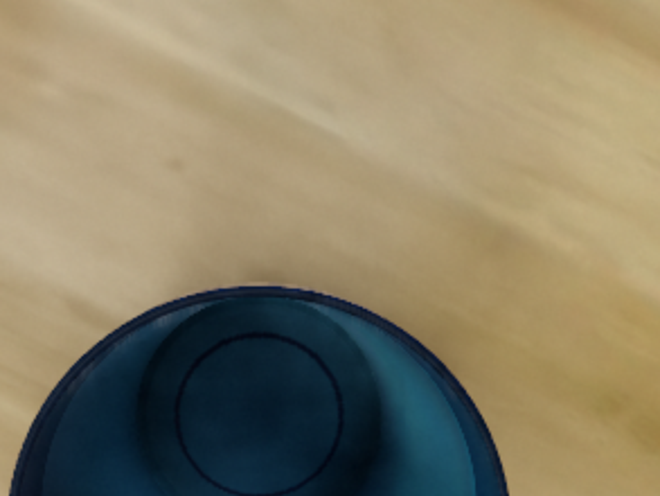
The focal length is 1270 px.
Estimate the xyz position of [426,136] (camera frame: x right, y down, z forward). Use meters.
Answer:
(0.020, -0.023, 0.270)

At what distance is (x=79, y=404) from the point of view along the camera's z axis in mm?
210

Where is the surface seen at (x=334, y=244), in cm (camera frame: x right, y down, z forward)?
(0.1, -0.1, 27.1)

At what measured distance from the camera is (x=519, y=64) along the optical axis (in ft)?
0.89

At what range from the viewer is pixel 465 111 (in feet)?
0.89

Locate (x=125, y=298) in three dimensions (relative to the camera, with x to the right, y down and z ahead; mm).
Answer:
(-44, 11, 270)

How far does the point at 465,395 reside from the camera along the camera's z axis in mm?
189

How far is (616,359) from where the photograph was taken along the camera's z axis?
277mm

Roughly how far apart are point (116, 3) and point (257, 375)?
83 mm

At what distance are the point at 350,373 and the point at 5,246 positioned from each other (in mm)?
78

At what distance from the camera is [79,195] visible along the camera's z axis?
0.27m

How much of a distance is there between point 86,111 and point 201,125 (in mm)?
24

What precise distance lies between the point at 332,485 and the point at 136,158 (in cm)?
8.1

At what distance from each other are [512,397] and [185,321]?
72 mm

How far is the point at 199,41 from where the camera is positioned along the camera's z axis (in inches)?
10.47

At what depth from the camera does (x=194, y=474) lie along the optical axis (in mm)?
271

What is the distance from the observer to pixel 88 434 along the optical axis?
0.747 feet
